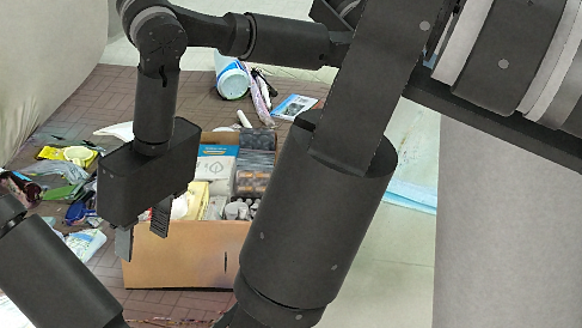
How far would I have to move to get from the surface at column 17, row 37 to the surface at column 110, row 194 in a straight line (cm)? 60
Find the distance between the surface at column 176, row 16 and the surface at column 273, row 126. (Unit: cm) 73
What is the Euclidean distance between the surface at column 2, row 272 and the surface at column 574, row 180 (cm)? 57
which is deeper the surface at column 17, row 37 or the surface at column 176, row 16 surface at column 17, row 37
